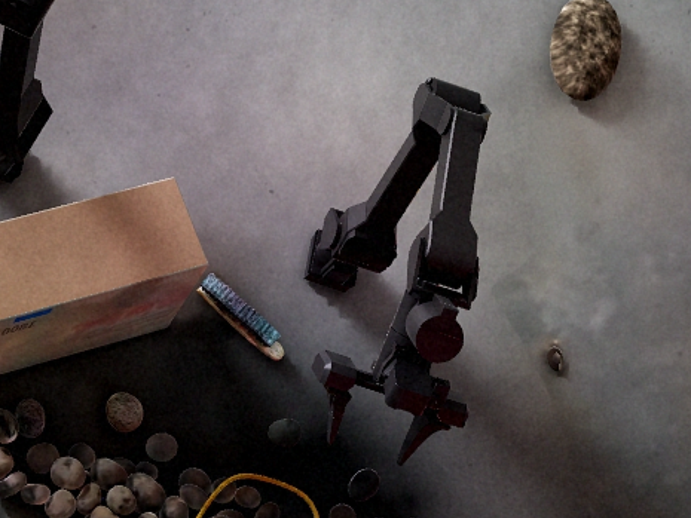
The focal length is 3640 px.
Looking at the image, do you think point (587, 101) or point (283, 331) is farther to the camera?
point (587, 101)

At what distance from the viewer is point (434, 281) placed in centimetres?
424.9

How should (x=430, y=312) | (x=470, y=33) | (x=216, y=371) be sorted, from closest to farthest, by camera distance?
(x=430, y=312) < (x=216, y=371) < (x=470, y=33)

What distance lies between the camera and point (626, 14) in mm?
5037

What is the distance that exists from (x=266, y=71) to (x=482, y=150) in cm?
31.4

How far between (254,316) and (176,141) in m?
0.262

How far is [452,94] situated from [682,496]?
71.9 centimetres

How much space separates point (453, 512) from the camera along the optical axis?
4664mm

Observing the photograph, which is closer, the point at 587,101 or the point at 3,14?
the point at 3,14

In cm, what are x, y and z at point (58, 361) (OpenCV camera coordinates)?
(-35.7, 12.8, 453.3)

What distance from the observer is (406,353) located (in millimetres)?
4255

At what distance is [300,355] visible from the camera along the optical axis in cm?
466.2

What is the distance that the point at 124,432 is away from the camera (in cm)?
453.1

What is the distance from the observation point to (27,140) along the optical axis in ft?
14.785

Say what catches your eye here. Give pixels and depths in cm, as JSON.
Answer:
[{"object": "closed cardboard carton", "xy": [89, 270], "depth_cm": 439.2}]

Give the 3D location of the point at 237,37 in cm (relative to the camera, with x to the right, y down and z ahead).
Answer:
(-14.3, -29.1, 479.2)

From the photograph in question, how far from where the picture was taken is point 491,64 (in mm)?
4926

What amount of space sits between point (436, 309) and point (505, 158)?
2.374ft
